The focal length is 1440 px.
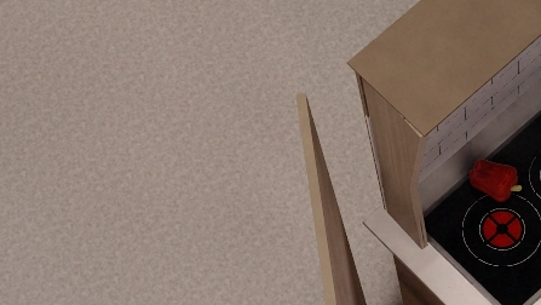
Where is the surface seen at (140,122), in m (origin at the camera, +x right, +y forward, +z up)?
(-0.246, 2.733, 0.056)

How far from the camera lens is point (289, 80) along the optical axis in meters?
2.722

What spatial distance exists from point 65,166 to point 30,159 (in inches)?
2.85

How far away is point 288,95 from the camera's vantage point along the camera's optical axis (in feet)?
8.889

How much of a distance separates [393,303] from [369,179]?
24.1 centimetres

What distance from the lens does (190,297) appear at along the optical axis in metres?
2.571

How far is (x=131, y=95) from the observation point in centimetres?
276.1

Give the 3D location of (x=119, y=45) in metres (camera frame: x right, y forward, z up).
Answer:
(-0.295, 2.811, 0.209)

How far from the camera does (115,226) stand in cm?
265.1

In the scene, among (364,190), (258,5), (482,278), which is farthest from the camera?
(258,5)

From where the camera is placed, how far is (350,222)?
2584mm

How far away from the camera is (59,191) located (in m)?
2.698

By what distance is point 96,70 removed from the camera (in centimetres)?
279.5

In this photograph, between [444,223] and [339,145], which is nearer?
[444,223]

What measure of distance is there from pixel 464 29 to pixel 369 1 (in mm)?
1181

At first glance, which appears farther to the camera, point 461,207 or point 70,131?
point 70,131

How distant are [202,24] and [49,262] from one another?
0.550 metres

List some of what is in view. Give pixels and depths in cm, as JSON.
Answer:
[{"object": "red bell pepper", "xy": [489, 177], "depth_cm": 192.8}]
